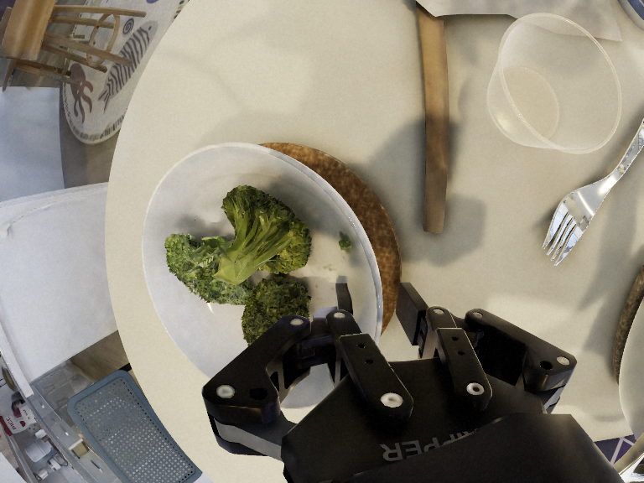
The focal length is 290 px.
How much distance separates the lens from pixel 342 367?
98 millimetres

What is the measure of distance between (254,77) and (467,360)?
22.5 centimetres

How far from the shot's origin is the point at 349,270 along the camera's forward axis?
0.18 meters

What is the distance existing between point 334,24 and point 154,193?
17.2cm

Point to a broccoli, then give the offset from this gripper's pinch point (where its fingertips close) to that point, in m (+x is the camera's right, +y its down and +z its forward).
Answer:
(256, 244), offset (-0.068, -0.032, -0.008)

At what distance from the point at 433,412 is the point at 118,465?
40.59 inches

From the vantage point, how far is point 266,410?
0.07 m

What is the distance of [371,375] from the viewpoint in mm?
79

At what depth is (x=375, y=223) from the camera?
184mm

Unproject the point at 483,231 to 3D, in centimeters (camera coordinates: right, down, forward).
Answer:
(10.6, -0.6, 17.0)

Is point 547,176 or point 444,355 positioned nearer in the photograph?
point 444,355

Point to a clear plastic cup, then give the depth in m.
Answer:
[533, 87], 0.134 m

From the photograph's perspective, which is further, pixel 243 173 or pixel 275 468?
pixel 275 468

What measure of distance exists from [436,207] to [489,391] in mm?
126

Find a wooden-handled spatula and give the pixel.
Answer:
[433,38]

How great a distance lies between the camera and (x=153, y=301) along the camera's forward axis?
20.0 cm

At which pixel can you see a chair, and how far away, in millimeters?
(111, 380), 670 millimeters

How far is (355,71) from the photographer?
17.2 cm

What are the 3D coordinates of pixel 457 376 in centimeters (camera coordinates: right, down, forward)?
(4.1, 4.1, 7.5)

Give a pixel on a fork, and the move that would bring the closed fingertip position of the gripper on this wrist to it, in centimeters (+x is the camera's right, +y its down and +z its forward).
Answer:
(590, 195), offset (14.8, -6.4, -3.9)

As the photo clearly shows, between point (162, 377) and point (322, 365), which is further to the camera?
point (162, 377)

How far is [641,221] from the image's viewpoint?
0.12 metres
